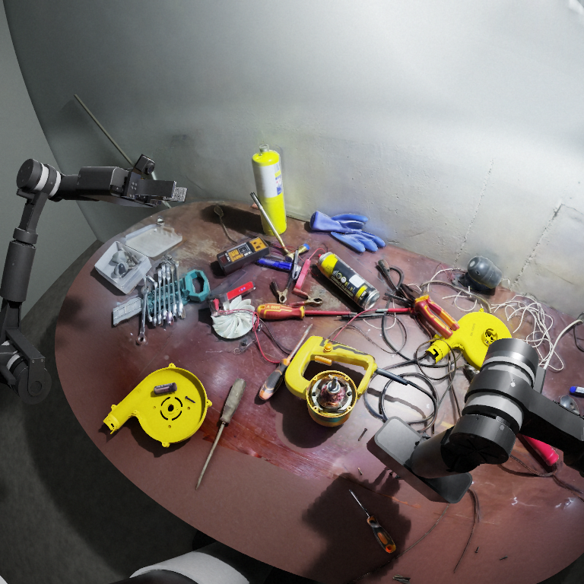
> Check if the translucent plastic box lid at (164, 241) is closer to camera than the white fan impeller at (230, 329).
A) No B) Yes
A
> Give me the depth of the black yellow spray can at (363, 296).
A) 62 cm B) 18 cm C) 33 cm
A
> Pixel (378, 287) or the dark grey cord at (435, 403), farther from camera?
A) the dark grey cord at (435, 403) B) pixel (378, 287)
B
